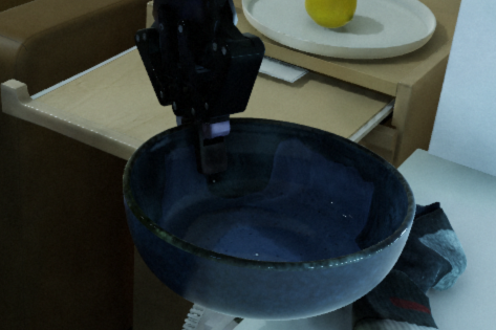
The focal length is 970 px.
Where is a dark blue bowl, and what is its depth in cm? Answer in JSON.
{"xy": [260, 218], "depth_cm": 67.3}
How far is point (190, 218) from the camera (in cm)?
65.3
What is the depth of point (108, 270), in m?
1.620
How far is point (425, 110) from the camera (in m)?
1.250
